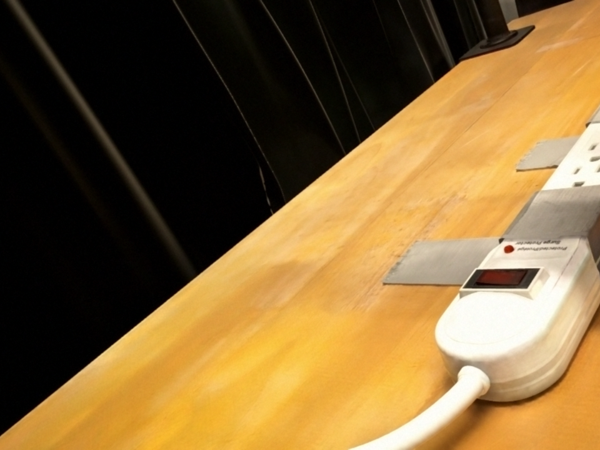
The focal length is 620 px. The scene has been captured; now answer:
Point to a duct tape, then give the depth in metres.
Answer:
[573, 206], 0.295 metres

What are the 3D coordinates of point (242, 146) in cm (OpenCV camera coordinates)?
(-5.3, -7.2, 57.0)

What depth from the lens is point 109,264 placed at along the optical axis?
19.79 inches

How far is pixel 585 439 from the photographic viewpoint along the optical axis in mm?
211

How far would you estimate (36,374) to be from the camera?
51.0cm

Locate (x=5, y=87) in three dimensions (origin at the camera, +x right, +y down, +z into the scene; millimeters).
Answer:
(-211, -99, 452)

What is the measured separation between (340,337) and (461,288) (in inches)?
3.80

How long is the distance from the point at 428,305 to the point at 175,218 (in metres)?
0.33

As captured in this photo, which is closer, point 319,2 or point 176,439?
point 176,439

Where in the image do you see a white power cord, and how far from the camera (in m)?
[442, 410], 0.228 m

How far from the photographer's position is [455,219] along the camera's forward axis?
411 mm

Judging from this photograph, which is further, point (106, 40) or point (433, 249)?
point (106, 40)

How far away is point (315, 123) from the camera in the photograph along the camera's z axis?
0.66 meters

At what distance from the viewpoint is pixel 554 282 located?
0.823 ft

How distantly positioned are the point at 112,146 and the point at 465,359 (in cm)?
41.2

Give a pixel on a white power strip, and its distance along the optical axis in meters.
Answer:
(499, 344), 0.233 meters

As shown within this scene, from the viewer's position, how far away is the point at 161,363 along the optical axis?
1.378ft

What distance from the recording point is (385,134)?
2.226ft

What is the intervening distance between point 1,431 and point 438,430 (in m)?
0.41
